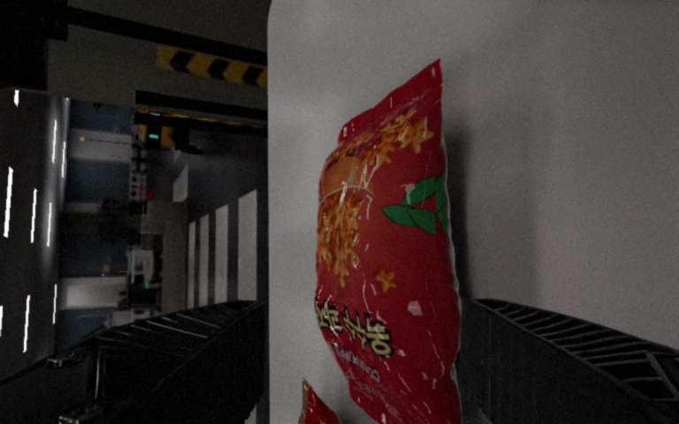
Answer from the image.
> How should the TCP move, along its own three axes, to reach the spot at pixel (431, 185)?
1.8 in right, 2.1 in up, 4.1 in forward
> How should the TCP move, along its own three axes, to reach the spot at pixel (660, 128)?
5.0 in right, 2.9 in up, 1.8 in forward
> How should the TCP move, along its own three axes, to reach the spot at pixel (457, 421)?
2.2 in right, 2.9 in down, 3.4 in forward
> How far is it from the fingertips to the red snack bag seen at (362, 300)?
approximately 5.1 in
